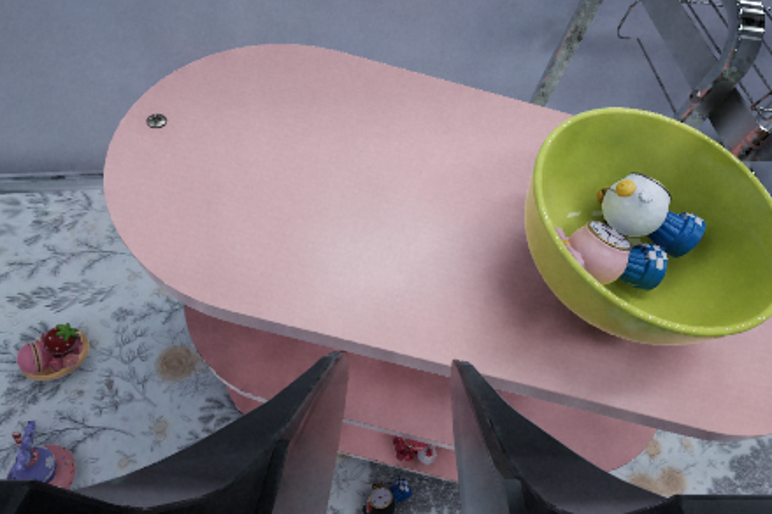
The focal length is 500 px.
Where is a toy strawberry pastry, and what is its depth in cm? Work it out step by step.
Pixel: (72, 351)
Endpoints: (42, 335), (65, 375)
Apparent size = √((65 − 42)² + (375 − 335)²) = 46 px
True size ≈ 4.8 cm
Depth = focal length × true size ÷ apparent size = 500 × 4.8 ÷ 46 = 52.2 cm
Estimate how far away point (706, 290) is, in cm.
23.4
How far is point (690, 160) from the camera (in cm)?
24.6
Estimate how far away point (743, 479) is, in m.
0.585
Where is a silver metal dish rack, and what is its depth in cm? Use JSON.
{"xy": [714, 93], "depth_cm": 35.2}
